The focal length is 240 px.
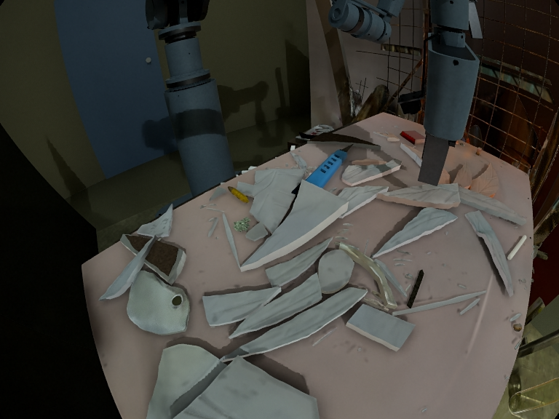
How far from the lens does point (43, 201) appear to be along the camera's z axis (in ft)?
2.860

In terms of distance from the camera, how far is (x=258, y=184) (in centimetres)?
36.7

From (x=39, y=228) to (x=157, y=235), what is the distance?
1.088m

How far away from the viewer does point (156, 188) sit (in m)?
1.791

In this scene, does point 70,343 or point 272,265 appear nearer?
point 272,265

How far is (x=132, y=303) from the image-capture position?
21.3cm

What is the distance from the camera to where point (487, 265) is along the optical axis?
21.5cm

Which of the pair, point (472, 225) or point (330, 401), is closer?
point (330, 401)

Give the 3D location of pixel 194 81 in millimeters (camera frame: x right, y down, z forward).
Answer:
(-229, -347, 552)

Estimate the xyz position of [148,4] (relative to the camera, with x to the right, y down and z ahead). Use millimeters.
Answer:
(-342, -536, 391)

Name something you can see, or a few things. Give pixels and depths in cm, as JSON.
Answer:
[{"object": "brown faced fragment", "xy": [159, 260], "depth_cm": 25.4}]

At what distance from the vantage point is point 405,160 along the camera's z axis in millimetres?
414

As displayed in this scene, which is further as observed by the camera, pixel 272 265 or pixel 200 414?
pixel 272 265

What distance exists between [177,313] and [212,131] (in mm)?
564

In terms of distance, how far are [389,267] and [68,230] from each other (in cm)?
157.8

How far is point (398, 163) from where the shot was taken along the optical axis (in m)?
0.381

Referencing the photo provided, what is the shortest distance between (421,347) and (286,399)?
0.422 ft

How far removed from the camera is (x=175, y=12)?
43.1 centimetres
